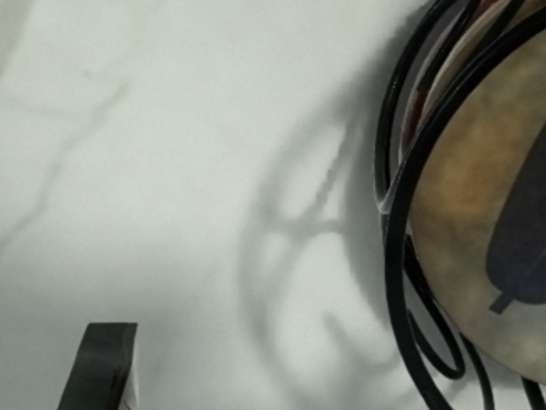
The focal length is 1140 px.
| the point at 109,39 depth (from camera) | 27.9 cm |
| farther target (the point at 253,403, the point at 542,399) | the point at 253,403 |
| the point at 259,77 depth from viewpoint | 28.3 cm |
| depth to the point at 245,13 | 27.7 cm |
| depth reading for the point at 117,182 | 29.1 cm |
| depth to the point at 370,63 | 28.2 cm |
